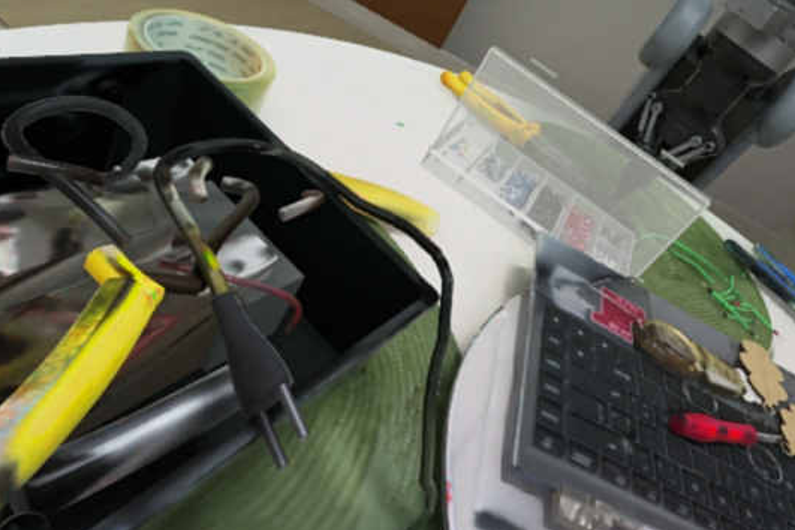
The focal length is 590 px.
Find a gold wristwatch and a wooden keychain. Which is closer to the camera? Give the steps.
Gold wristwatch: pixel (668, 342), depth ≈ 40.9 cm
Wooden keychain: pixel (756, 358), depth ≈ 47.7 cm
Depths: 40.9 < 47.7
Closer: gold wristwatch
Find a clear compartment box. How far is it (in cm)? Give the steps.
Location: (500, 129)
Edge pixels: (456, 106), (663, 252)
Apparent span = √((663 − 456)² + (252 − 106)²) = 253 px
Physical span ≈ 20.8 cm
Distance from the camera = focal length × physical span / apparent span = 590 × 20.8 / 253 = 48.5 cm
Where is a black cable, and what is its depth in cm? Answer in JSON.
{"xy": [250, 381], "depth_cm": 18.5}
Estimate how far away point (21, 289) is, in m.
0.195
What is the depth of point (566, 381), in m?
0.354
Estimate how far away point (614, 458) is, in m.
0.327
